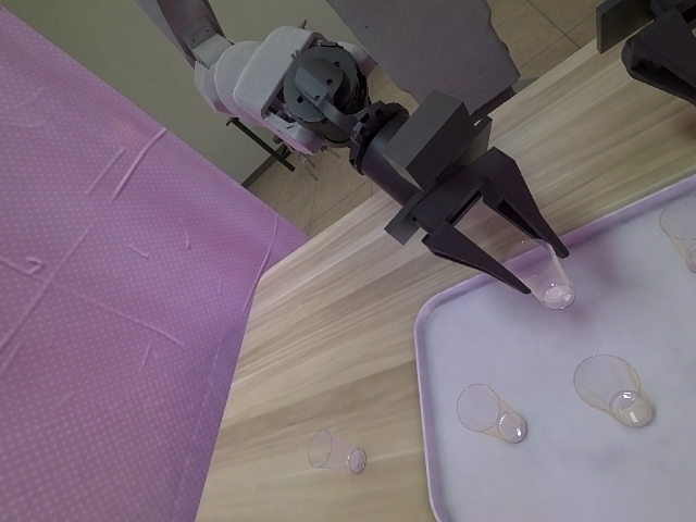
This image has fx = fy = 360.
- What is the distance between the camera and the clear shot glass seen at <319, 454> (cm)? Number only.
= 36.3
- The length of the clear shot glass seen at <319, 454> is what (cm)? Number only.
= 5.8
